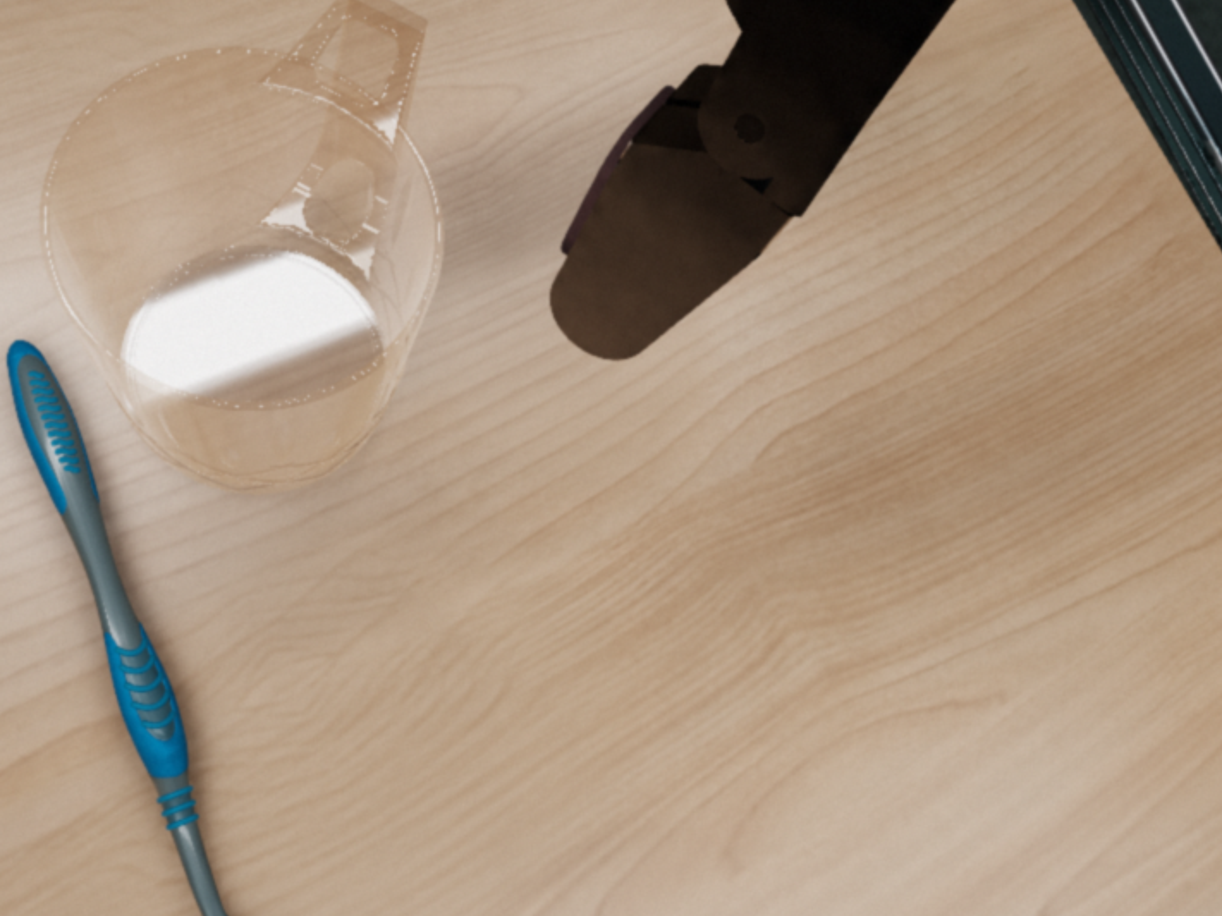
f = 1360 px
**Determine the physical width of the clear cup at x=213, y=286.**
That'd be about 8 cm.

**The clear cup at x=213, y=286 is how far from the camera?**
About 36 cm from the camera.

